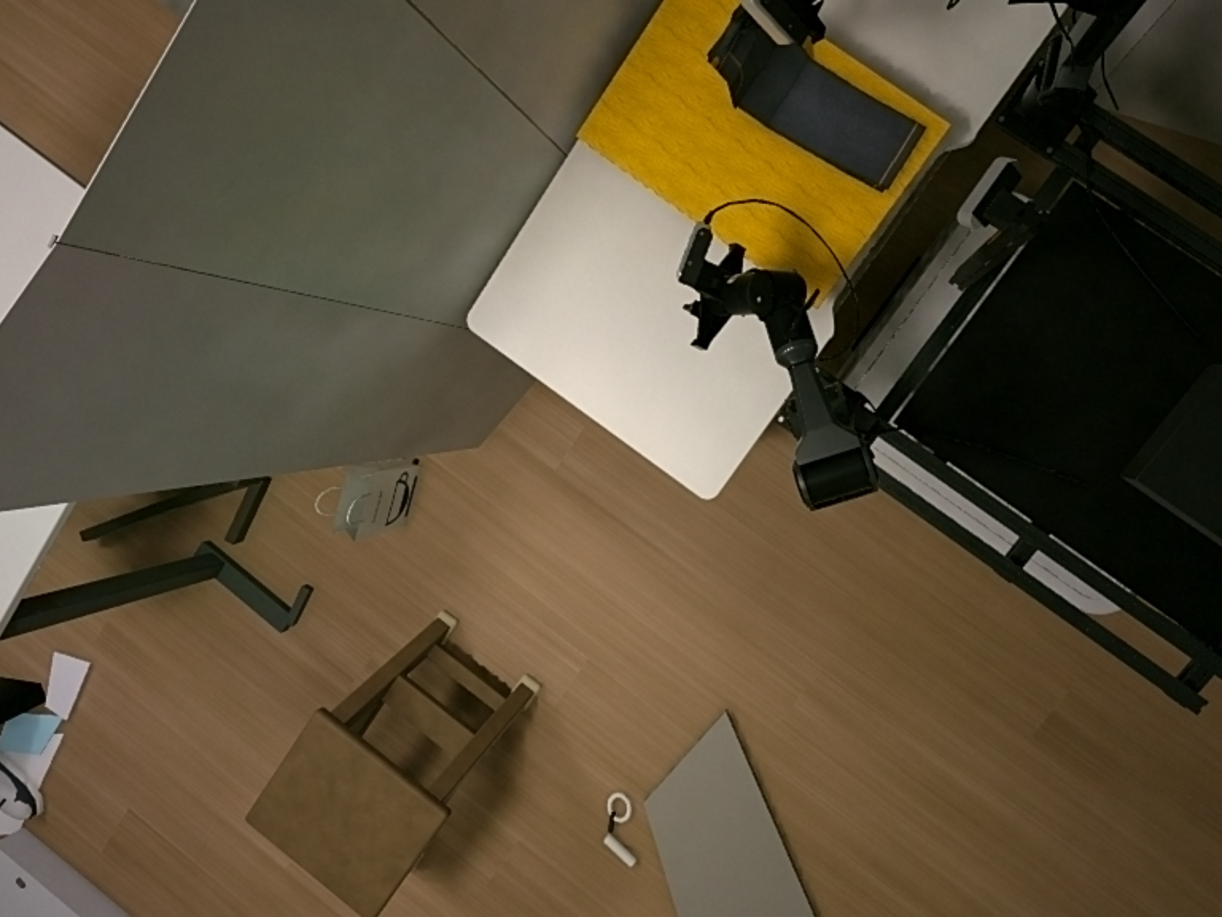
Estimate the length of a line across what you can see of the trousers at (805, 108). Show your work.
True span: about 12.9 cm
Opposite edges: (787, 140), (829, 70)
Span in the image = sqrt((829 - 787)^2 + (140 - 70)^2) = 82 px
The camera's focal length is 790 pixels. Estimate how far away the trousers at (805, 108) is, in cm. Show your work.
Depth = focal length * true span / span in the image = 790 * 12.9 / 82 = 124.3 cm
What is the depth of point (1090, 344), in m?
1.336
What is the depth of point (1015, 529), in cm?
135.3
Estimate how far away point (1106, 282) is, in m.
1.325
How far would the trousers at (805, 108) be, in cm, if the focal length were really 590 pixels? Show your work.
Depth = focal length * true span / span in the image = 590 * 12.9 / 82 = 92.8 cm
